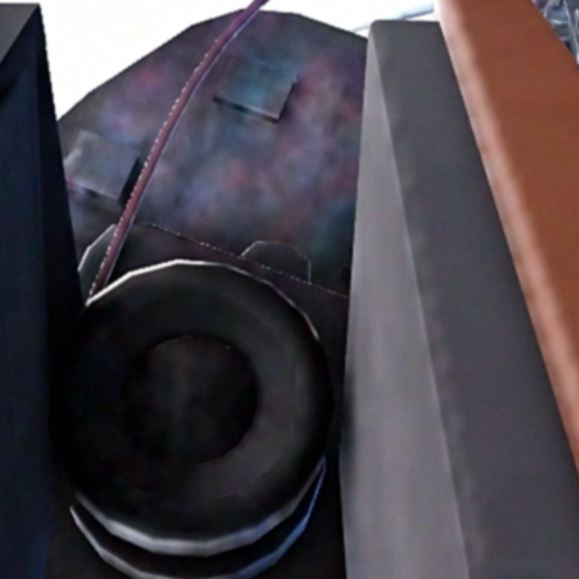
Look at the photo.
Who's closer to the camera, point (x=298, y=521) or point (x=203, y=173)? point (x=298, y=521)
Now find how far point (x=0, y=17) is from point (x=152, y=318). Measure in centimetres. 1.7 cm
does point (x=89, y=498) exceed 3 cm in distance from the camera yes
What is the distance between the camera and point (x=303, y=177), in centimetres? 9.4 cm
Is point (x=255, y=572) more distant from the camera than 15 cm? no
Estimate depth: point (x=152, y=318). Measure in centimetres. 6.5 cm
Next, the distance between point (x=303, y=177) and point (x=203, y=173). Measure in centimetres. 0.7 cm
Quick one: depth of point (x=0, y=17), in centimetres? 5.6 cm
